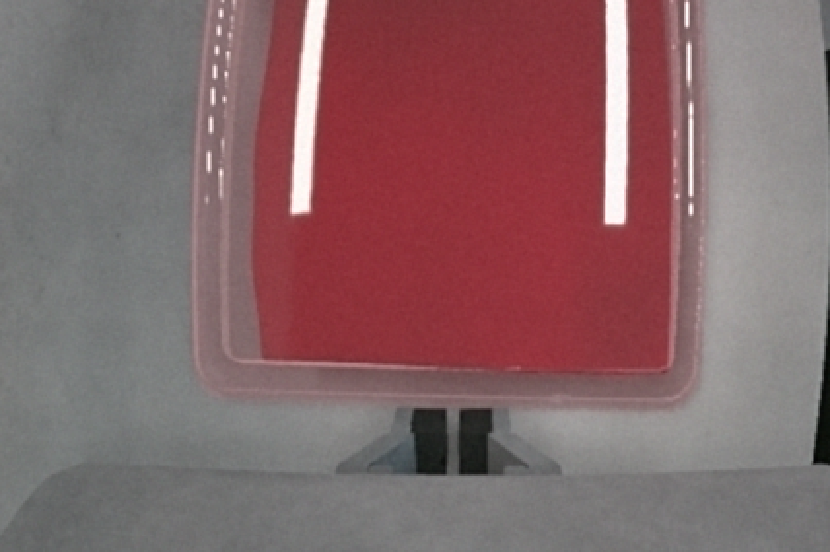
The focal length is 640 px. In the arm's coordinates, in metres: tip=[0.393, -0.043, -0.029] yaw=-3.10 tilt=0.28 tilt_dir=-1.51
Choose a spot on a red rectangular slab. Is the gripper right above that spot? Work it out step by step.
Red rectangular slab: pixel (339, 189)
Going straight down, the gripper lands at: (456, 411)
Gap right in the image ≈ -0.032 m
Gap up in the image ≈ 0.069 m
Image right, in the arm's axes = (cos(yaw), sin(yaw)) = (cos(-3.10), sin(-3.10)) = (-0.999, -0.042)
Image up, in the arm's axes = (-sin(yaw), cos(yaw)) = (0.042, -0.999)
Move = gap right * image right + gap up * image up = -0.032 * (-0.999, -0.042) + 0.069 * (0.042, -0.999) = (0.035, -0.068) m
Goal = tip + move = (0.393, -0.043) + (0.035, -0.068) = (0.428, -0.111) m
Distance to move = sqrt(0.035^2 + (-0.068)^2) = 0.076 m
Lined up (within 0.02 m)? 0.076 >= 0.02, so no
